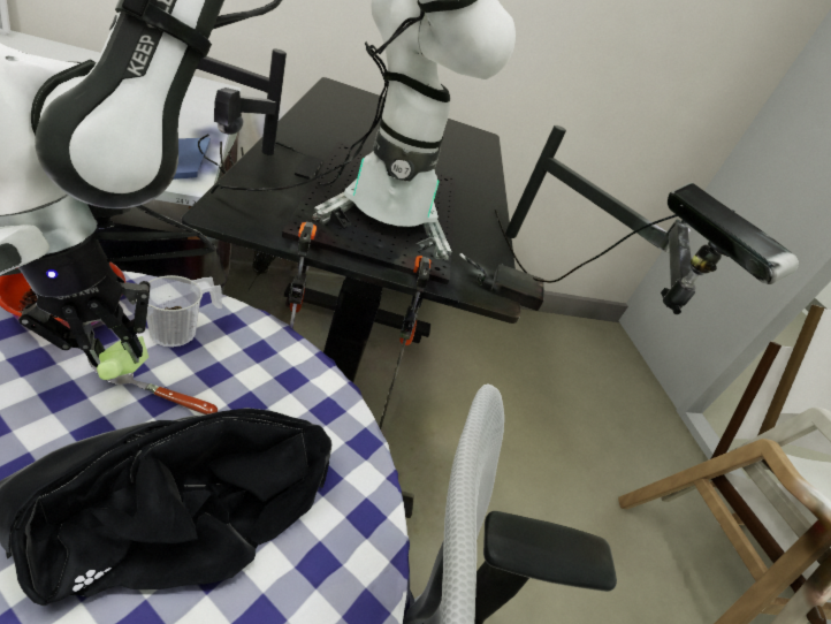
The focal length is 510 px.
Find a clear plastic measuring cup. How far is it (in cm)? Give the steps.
Position in the image: (172, 333)
Endpoints: (182, 345), (186, 277)
Apparent size = √((186 - 182)² + (345 - 277)²) = 68 px
True size ≈ 10.8 cm
Distance = focal length · true size / apparent size = 510 · 10.8 / 68 = 81.0 cm
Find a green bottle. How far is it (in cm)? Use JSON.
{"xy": [112, 367], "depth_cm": 58.0}
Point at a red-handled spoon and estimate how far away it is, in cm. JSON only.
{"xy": [192, 401], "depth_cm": 73.1}
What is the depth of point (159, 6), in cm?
39.7
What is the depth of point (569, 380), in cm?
226.1
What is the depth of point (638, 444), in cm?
207.7
